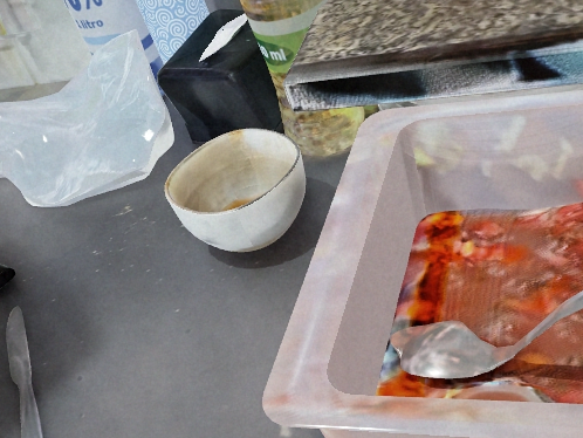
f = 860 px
Work out how far the white plastic bag near (90, 128) is from the camera's viewpoint.
=> about 91.0 centimetres
Work out how far pixel (76, 12) is from the camera's viewpoint.
=> about 94.5 centimetres
Work out how far the small white bowl near (230, 190) is from the camera's viewpoint.
=> about 78.5 centimetres
Work out how far the spoon near (460, 360) is from the camera's viewpoint.
=> about 52.9 centimetres
Work out how far pixel (272, 248) is from the camera's viewpoint.
=> about 73.6 centimetres
Work out how far pixel (348, 60) is from the camera's viewpoint.
=> about 64.6 centimetres
What is the direct line distance between the small white bowl near (230, 190) and the spoon near (460, 360)?
=> about 32.3 centimetres
Tell me the distance between the camera and pixel (350, 94).
=> about 63.9 centimetres
